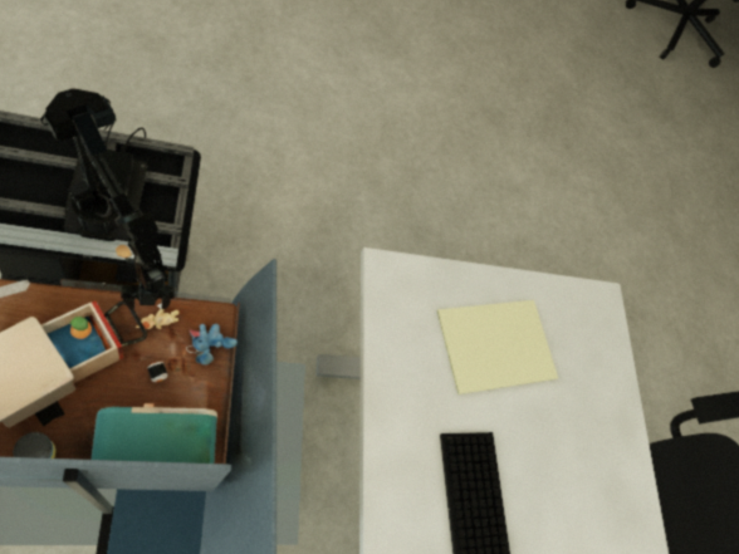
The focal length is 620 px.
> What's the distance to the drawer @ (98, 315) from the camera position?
Roughly 123 cm from the viewpoint.
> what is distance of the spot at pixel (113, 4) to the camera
245 cm from the camera.
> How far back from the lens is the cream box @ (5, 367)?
Maybe 113 cm.
